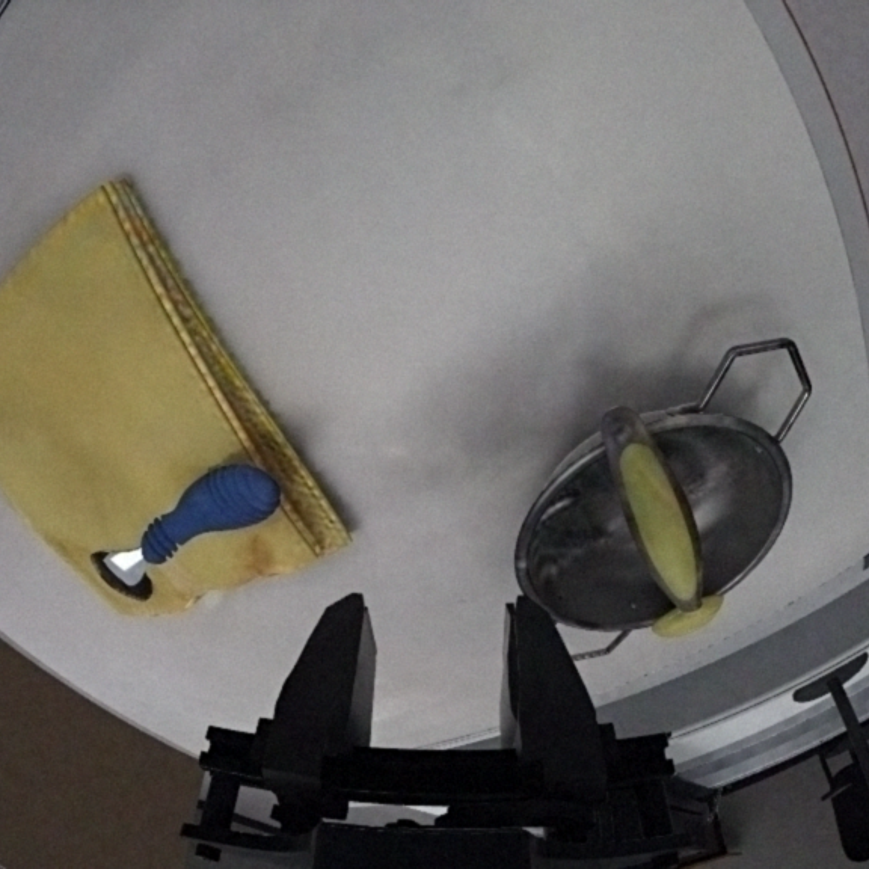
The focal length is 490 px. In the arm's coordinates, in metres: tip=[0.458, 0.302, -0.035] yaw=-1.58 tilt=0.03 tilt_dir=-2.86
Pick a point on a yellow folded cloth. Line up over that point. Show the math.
Yellow folded cloth: pixel (49, 417)
Where the gripper would land: (440, 481)
Gap right in the picture ≈ -0.147 m
Gap up in the picture ≈ 0.035 m
Picture right, in the arm's axes = (cos(yaw), sin(yaw)) = (cos(-1.58), sin(-1.58)) = (-0.009, -1.000)
Picture up, in the arm's axes = (-sin(yaw), cos(yaw)) = (1.000, -0.009)
Move = gap right * picture right + gap up * picture up = -0.147 * (-0.009, -1.000) + 0.035 * (1.000, -0.009) = (0.036, 0.147) m
Goal = tip + move = (0.458, 0.302) + (0.036, 0.147) = (0.494, 0.449) m
Length of the move = sqrt(0.036^2 + 0.147^2) = 0.151 m
Already lined up (within 0.02 m)? 0.151 >= 0.02, so no
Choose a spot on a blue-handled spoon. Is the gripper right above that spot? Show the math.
Blue-handled spoon: pixel (251, 491)
Where the gripper would land: (440, 481)
Gap right in the picture ≈ -0.055 m
Gap up in the picture ≈ 0.019 m, after correcting for the viewing angle (in raw pixels, the point is below the landing spot)
Picture right, in the arm's axes = (cos(yaw), sin(yaw)) = (cos(-1.58), sin(-1.58)) = (-0.009, -1.000)
Picture up, in the arm's axes = (-sin(yaw), cos(yaw)) = (1.000, -0.009)
Move = gap right * picture right + gap up * picture up = -0.055 * (-0.009, -1.000) + 0.019 * (1.000, -0.009) = (0.019, 0.055) m
Goal = tip + move = (0.458, 0.302) + (0.019, 0.055) = (0.477, 0.357) m
Length of the move = sqrt(0.019^2 + 0.055^2) = 0.058 m
Lined up (within 0.02 m)? 0.058 >= 0.02, so no
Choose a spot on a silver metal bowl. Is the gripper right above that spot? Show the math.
Silver metal bowl: pixel (740, 469)
Where the gripper would land: (440, 481)
Gap right in the picture ≈ 0.108 m
Gap up in the picture ≈ 0.011 m
Picture right, in the arm's axes = (cos(yaw), sin(yaw)) = (cos(-1.58), sin(-1.58)) = (-0.009, -1.000)
Picture up, in the arm's axes = (-sin(yaw), cos(yaw)) = (1.000, -0.009)
Move = gap right * picture right + gap up * picture up = 0.108 * (-0.009, -1.000) + 0.011 * (1.000, -0.009) = (0.010, -0.108) m
Goal = tip + move = (0.458, 0.302) + (0.010, -0.108) = (0.468, 0.194) m
Length of the move = sqrt(0.010^2 + (-0.108)^2) = 0.108 m
Lined up (within 0.02 m)? 0.108 >= 0.02, so no
